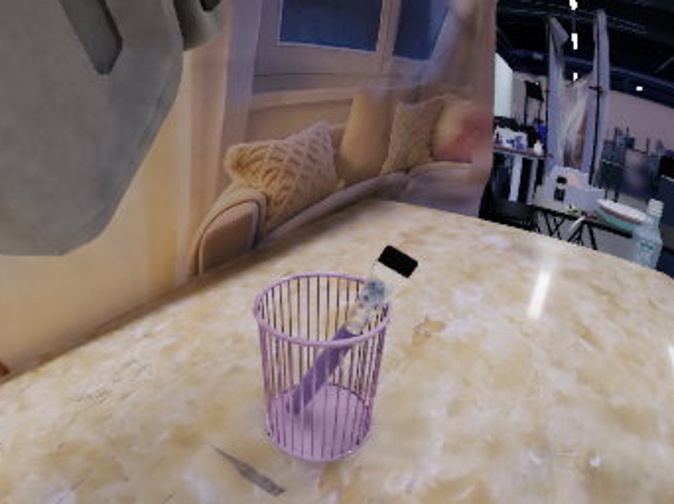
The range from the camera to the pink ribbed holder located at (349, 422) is two hundred thirty-seven millimetres.
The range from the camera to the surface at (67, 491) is one hundred fifty millimetres.
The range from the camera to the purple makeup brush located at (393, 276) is one hundred ninety-four millimetres.
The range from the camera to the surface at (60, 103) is fifty-seven millimetres.
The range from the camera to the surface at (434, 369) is two hundred ninety-eight millimetres.
